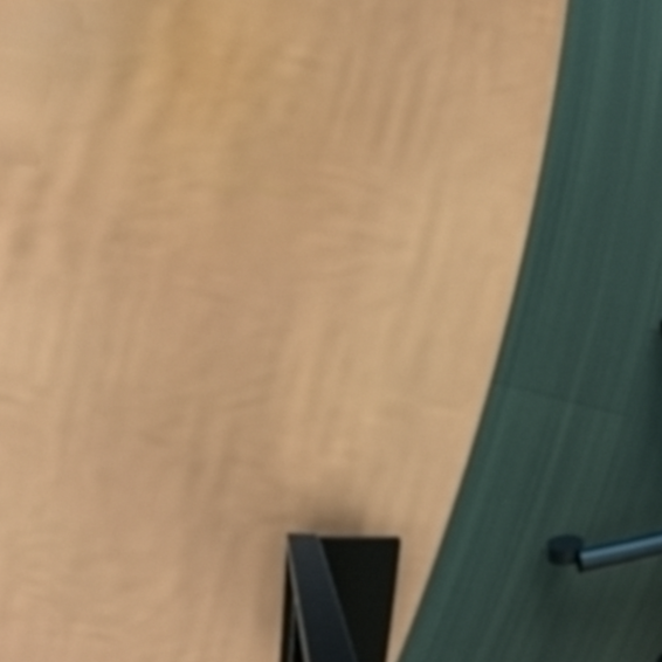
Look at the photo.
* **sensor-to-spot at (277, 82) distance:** 6 inches.
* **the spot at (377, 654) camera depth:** 5 inches.
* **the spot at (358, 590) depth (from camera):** 5 inches.
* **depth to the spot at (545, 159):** 36 inches.
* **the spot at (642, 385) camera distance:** 38 inches.
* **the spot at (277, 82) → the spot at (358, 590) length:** 4 inches.
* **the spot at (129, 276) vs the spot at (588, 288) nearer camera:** The spot at (129, 276).
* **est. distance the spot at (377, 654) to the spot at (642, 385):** 37 inches.
